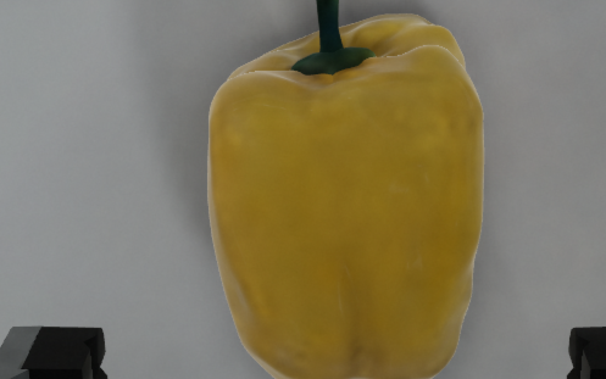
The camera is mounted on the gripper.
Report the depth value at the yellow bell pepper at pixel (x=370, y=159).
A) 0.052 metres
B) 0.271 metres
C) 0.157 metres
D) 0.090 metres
B
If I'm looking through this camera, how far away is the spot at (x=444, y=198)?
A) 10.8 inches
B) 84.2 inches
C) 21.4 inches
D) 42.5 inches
A
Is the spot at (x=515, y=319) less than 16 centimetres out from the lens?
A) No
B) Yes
A
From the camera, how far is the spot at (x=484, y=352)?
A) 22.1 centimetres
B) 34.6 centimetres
B
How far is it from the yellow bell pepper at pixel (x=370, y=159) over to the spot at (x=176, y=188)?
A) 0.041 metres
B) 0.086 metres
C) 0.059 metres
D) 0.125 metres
B
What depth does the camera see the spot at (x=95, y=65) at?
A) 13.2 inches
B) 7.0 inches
A
